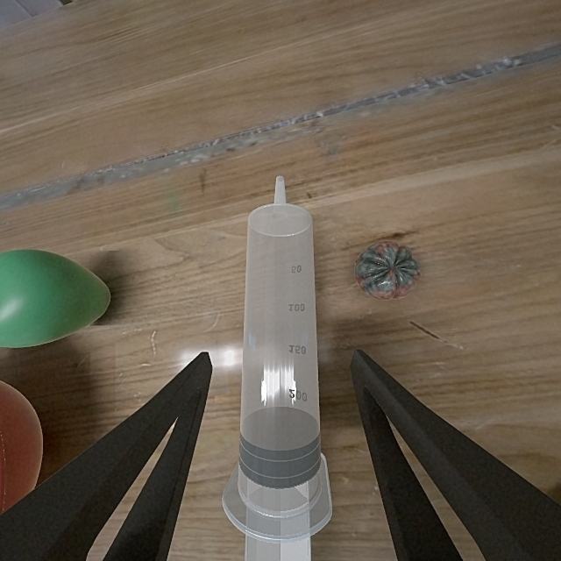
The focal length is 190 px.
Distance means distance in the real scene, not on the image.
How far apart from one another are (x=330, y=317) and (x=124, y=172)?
0.25 m

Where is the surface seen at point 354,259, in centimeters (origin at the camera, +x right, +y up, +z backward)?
(5.9, 1.7, -15.2)

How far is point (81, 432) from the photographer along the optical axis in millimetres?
163

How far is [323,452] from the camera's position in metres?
0.14

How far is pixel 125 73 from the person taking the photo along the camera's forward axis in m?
0.21

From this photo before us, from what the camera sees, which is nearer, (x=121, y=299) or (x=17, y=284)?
(x=17, y=284)

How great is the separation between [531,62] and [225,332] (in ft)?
1.09

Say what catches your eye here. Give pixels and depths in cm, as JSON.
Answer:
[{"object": "syringe", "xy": [273, 500], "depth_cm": 8.7}, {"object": "small ribbed ball", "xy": [397, 273], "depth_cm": 11.9}]

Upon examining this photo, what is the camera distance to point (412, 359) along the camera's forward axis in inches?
5.37

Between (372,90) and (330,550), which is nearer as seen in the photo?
(330,550)

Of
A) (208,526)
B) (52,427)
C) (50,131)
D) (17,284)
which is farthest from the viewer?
(50,131)

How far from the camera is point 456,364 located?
13.2 centimetres

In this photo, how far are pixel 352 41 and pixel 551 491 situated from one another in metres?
0.38

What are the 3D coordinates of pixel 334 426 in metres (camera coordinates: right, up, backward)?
(0.039, -0.106, -0.137)

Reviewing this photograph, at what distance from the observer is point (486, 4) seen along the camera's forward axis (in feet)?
0.55

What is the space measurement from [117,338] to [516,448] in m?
0.31

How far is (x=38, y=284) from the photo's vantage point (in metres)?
0.12

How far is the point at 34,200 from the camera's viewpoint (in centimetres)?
20.7
